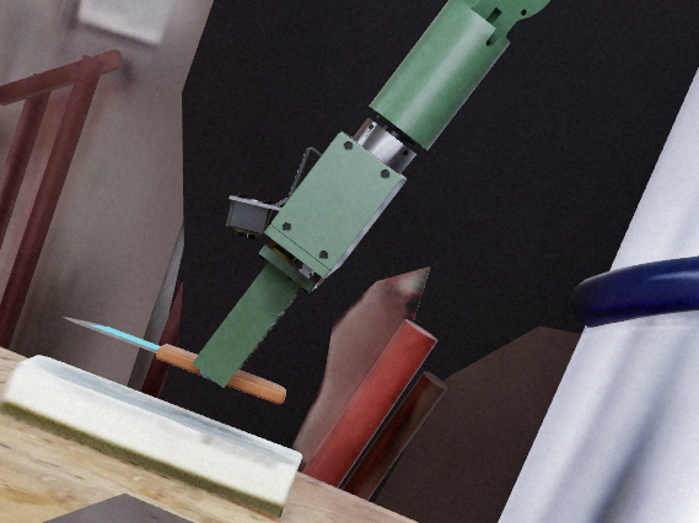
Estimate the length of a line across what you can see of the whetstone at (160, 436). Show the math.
True size ≈ 18.0 cm
Edges: (7, 378), (290, 486)
Size in pixels = √((290 - 7)² + (486 - 378)²) = 303 px
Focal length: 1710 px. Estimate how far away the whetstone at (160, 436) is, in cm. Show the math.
Depth = focal length × true size / size in pixels = 1710 × 18.0 / 303 = 101.6 cm
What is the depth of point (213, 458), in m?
1.010
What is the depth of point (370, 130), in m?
0.997
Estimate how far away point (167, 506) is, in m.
0.950
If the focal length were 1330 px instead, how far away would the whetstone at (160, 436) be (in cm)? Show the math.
Depth = focal length × true size / size in pixels = 1330 × 18.0 / 303 = 79.0 cm
